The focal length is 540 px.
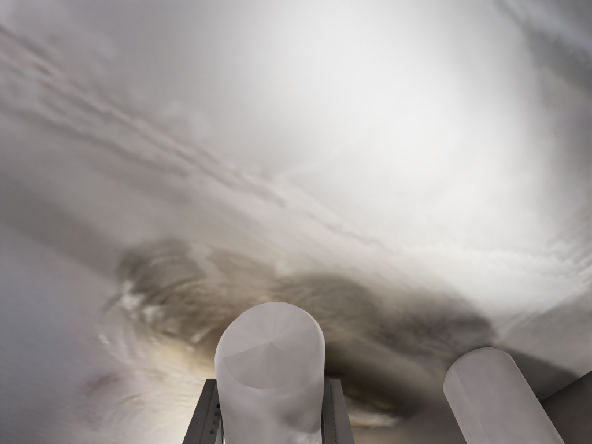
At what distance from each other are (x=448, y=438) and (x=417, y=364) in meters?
0.074

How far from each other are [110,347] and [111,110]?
0.319ft

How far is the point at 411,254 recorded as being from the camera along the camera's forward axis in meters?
0.198

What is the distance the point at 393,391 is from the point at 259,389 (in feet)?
0.407

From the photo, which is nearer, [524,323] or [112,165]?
[112,165]

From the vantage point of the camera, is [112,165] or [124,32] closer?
[124,32]

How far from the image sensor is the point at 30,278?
0.177m

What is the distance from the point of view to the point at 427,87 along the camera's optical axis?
157 millimetres

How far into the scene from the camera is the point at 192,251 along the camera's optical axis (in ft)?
0.593

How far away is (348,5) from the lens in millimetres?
139

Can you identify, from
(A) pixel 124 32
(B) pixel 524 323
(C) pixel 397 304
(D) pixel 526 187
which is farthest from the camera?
(B) pixel 524 323

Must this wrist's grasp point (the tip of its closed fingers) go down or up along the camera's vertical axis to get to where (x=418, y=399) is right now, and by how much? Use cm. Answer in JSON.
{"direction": "down", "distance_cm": 2.6}

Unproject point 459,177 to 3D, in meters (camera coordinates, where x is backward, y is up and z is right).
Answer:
(-0.179, 0.015, 0.054)

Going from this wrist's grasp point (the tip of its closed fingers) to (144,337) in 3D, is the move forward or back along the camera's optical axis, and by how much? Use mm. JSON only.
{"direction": "forward", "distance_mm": 21}

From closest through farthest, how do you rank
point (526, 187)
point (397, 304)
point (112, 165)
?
1. point (112, 165)
2. point (526, 187)
3. point (397, 304)

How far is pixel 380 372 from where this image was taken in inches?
9.45

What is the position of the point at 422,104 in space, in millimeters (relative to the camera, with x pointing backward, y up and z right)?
(-160, 35, 37)

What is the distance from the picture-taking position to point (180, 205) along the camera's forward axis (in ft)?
0.553

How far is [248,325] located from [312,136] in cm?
6.0

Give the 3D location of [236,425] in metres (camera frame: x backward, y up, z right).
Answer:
(-0.154, -0.058, -0.017)

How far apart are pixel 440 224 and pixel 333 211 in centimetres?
4.0

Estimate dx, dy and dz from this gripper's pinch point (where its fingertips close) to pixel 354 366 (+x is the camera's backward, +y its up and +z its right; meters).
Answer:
(-0.053, -0.004, 0.033)

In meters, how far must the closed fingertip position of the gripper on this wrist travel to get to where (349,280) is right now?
0.050

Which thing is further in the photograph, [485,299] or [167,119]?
[485,299]

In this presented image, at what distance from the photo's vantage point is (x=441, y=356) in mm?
240

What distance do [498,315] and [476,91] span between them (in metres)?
0.108

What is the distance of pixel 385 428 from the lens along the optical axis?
270 mm
